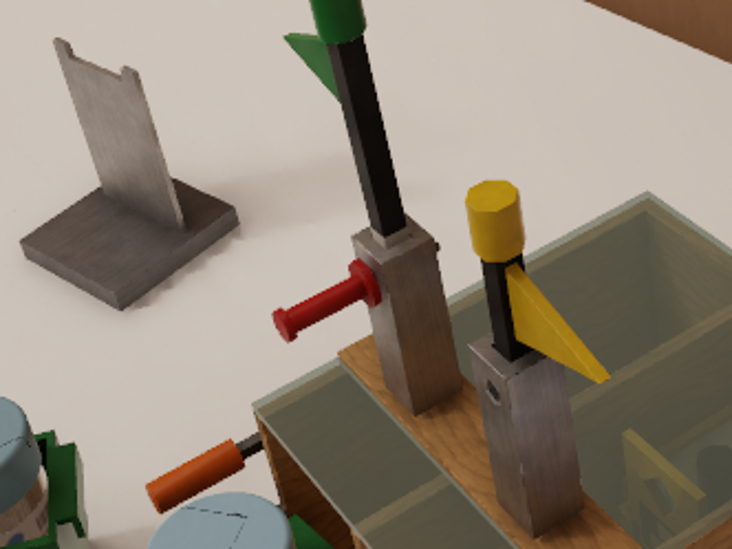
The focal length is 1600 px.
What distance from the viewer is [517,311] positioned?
0.45 meters

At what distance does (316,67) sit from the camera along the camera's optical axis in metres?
0.50

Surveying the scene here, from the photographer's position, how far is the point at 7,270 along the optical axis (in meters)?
0.84

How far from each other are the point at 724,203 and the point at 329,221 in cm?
20.0

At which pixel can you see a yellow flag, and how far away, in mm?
[501, 225], 428 mm

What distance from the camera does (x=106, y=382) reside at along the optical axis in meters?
0.76

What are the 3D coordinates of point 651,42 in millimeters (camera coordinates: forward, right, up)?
(897, 163, 132)

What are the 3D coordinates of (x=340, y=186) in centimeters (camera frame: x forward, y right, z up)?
(84.3, -1.3, 4.7)

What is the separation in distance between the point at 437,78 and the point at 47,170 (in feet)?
0.74

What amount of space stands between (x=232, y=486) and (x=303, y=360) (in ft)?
0.26

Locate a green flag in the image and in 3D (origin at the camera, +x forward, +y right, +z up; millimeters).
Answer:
(340, 73), at (478, -8, 60)

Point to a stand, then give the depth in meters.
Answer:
(124, 225), 0.828 meters

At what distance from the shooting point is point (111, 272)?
0.80 meters

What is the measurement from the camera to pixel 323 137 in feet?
2.89

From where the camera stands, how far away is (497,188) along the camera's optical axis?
1.418 feet

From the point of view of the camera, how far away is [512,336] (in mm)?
456
